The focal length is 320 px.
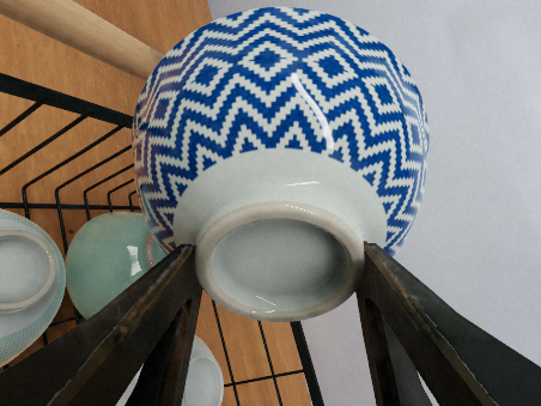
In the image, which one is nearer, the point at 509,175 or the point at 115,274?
the point at 115,274

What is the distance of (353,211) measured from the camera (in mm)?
87

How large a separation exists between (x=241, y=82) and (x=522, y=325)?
1.992ft

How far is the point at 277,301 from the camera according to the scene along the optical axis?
10.4cm

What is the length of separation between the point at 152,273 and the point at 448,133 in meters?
0.61

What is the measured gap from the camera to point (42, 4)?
13.1 centimetres

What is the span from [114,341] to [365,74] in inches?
3.32

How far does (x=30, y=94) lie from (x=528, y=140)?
63.5 cm

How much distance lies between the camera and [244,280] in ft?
0.33

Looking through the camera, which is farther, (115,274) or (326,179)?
(115,274)

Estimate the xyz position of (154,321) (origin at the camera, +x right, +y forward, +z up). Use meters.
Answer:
(-0.023, 0.066, -0.024)

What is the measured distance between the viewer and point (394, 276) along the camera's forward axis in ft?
0.24

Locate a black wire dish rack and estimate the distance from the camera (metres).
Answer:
[120,47], 0.164 metres

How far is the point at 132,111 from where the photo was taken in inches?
17.85

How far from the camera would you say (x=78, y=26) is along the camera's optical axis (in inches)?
5.71

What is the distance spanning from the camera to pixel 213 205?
0.283 ft

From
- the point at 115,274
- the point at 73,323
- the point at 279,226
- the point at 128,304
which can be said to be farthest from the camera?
the point at 73,323

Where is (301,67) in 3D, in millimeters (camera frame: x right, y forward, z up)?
(8, 83, 35)

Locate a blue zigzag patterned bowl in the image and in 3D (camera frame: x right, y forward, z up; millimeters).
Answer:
(290, 179), at (5, 81, 6)
